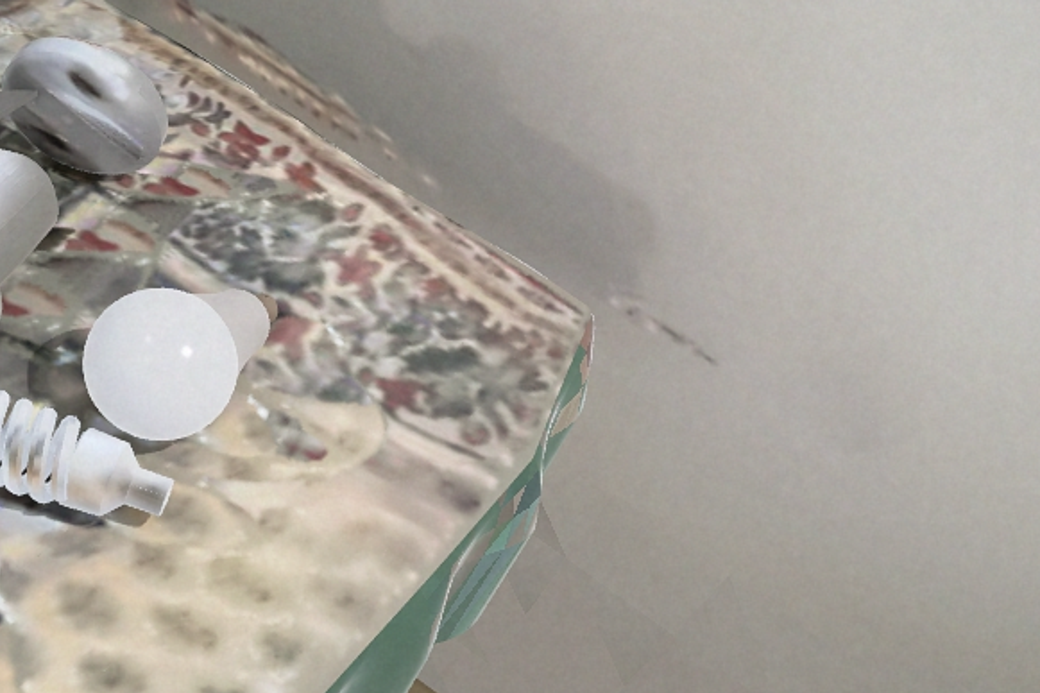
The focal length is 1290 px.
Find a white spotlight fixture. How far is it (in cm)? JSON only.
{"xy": [102, 119], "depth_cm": 82.7}
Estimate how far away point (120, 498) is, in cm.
71.7
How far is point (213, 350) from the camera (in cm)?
73.5
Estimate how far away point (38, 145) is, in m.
0.855
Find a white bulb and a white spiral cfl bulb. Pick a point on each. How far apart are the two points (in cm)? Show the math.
White bulb: at (151, 359), depth ≈ 71.6 cm
White spiral cfl bulb: at (111, 462), depth ≈ 70.7 cm
Gap in the image plane ≈ 6.0 cm
Depth gap = 71.6 - 70.7 = 0.9 cm
Straight-line distance = √(gap in the image plane² + depth gap²) = √(6.0² + 0.9²) = 6.1 cm
